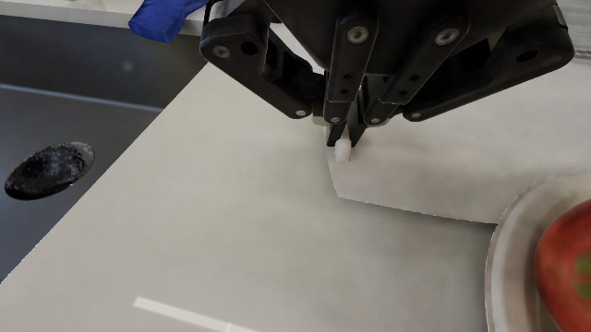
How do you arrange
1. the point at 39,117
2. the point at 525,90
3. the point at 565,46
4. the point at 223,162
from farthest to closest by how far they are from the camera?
the point at 39,117
the point at 525,90
the point at 223,162
the point at 565,46

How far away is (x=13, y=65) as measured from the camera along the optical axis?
17.98 inches

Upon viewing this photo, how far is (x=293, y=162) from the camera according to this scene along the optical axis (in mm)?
161

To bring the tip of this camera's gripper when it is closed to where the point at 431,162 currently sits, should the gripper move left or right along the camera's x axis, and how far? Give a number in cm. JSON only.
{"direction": "right", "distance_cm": 5.6}

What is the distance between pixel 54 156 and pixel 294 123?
0.427 metres

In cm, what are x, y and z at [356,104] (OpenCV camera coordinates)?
(3.4, -3.4, 13.7)

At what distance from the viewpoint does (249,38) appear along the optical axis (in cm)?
7.8

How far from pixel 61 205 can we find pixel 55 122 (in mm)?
205

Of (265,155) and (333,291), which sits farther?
(265,155)

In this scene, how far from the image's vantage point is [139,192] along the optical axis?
0.145m

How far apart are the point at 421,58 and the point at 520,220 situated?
9.4 cm

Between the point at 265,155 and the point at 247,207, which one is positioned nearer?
the point at 247,207

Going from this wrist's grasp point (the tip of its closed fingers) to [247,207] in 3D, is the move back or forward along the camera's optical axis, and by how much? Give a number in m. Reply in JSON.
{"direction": "back", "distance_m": 0.032}

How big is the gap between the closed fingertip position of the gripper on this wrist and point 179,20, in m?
0.263

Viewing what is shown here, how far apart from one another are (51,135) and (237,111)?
16.91 inches

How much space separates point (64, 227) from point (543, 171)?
0.283 meters

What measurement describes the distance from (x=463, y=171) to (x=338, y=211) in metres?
0.085

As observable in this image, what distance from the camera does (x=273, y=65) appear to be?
105mm

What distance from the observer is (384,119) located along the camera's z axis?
12.4 centimetres

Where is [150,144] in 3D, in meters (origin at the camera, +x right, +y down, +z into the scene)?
(-0.101, -0.015, 0.171)

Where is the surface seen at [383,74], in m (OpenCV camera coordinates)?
(0.035, -0.037, 0.097)

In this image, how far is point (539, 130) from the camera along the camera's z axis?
0.180 meters

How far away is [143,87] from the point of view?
0.427 meters

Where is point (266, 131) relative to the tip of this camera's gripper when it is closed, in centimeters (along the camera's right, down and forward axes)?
(-5.3, -0.3, 0.9)

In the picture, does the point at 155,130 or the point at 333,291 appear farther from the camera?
the point at 155,130

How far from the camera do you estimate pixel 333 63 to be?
0.082 m

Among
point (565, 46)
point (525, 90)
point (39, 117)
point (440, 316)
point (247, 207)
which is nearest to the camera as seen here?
point (565, 46)
